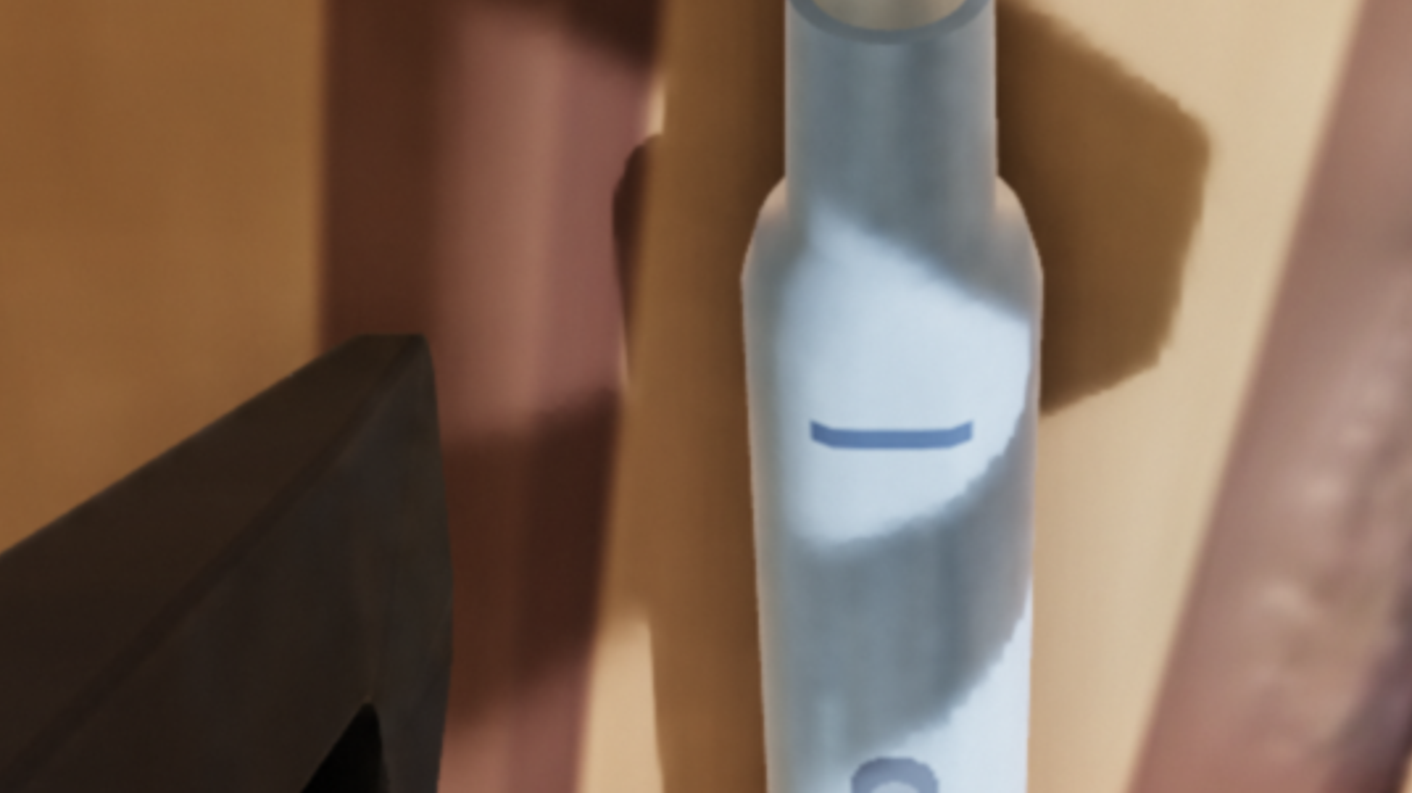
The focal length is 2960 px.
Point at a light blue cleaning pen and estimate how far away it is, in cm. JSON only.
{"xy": [899, 267], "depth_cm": 11.4}
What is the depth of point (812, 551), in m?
0.122
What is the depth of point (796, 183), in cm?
11.4
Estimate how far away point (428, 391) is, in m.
0.110
